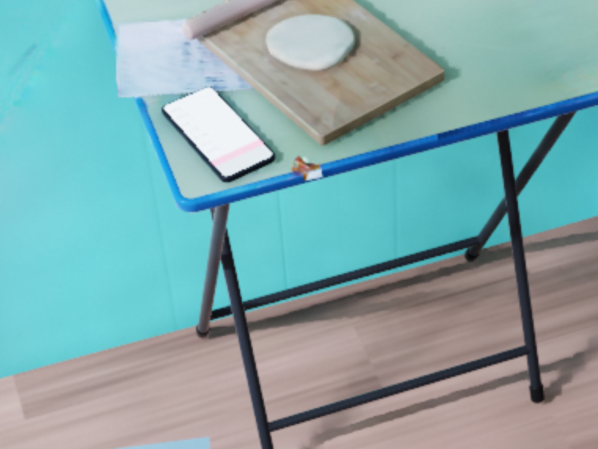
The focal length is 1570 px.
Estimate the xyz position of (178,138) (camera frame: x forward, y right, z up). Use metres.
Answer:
(1.944, -0.149, 0.106)

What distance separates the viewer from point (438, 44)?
2.047m

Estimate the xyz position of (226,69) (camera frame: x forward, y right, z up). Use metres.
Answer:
(2.029, -0.093, 0.200)

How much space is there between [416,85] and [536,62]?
0.169m

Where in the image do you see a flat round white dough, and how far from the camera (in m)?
[286, 36], 2.029 m

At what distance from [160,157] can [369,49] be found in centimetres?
31.3

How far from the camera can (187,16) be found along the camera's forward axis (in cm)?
211.6

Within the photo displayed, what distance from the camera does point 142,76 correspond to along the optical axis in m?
2.029

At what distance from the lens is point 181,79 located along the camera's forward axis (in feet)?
6.629

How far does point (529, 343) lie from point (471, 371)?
0.106m

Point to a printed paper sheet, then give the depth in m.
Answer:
[160,49], 2.065 m

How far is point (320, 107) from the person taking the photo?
1.943m

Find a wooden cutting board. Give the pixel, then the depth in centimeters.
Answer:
(386,68), 199.1 centimeters

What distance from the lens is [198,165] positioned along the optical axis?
1908 mm

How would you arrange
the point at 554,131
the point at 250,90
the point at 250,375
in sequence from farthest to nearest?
the point at 250,375 → the point at 554,131 → the point at 250,90

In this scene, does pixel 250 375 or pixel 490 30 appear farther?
pixel 250 375

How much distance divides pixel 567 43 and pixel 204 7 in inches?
19.29

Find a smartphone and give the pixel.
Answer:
(225,153)

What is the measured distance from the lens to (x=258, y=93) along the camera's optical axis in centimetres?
199.7

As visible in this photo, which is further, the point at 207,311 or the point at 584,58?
the point at 207,311

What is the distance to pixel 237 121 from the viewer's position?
76.63 inches
